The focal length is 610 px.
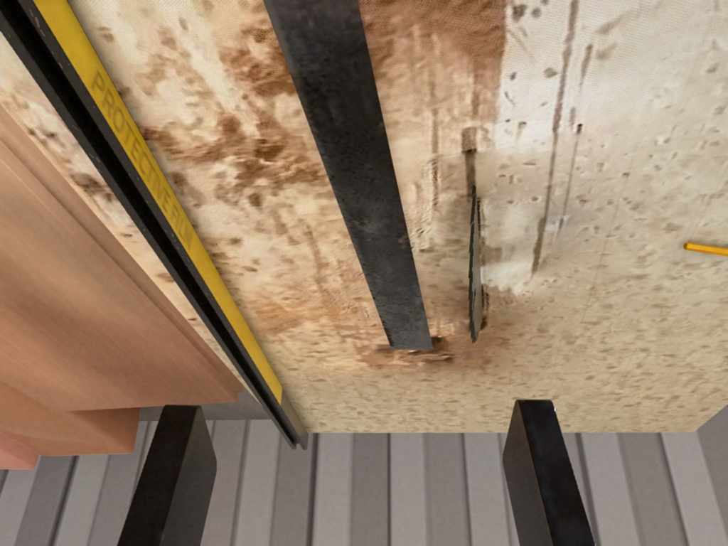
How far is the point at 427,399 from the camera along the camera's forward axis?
3.087 feet

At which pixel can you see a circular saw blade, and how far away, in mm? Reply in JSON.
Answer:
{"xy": [476, 290], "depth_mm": 566}

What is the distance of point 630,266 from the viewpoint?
0.579m

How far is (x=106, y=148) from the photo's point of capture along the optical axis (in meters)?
0.429

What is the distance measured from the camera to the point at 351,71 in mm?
381

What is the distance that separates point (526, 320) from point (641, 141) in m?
0.296

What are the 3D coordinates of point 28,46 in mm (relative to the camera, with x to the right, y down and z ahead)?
(-189, -128, 345)

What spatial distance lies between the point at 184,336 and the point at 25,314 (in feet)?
1.231

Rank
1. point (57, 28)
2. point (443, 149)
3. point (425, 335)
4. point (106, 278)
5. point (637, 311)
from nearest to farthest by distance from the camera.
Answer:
point (57, 28)
point (443, 149)
point (637, 311)
point (425, 335)
point (106, 278)

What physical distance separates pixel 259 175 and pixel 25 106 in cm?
16.7

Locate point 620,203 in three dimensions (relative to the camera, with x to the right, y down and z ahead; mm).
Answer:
(207, -56, 495)

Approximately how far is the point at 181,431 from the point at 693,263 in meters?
0.573

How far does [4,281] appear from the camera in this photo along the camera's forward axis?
4.410 ft

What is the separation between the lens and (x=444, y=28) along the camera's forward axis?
355 mm

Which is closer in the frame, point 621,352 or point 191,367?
point 621,352

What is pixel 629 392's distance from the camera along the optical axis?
2.892 ft

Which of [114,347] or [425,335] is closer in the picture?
[425,335]

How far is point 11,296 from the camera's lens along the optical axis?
140.1 centimetres
